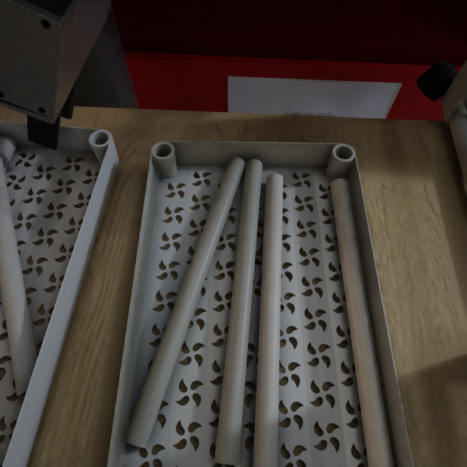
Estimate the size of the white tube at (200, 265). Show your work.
Real span ~ 26.0 cm
Edge pixels: (133, 445), (241, 158)
Span in the image = sqrt((241 - 133)**2 + (445 - 158)**2) = 307 px
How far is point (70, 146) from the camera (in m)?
0.402
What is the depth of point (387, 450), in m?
0.264
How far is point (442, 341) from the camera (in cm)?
32.0
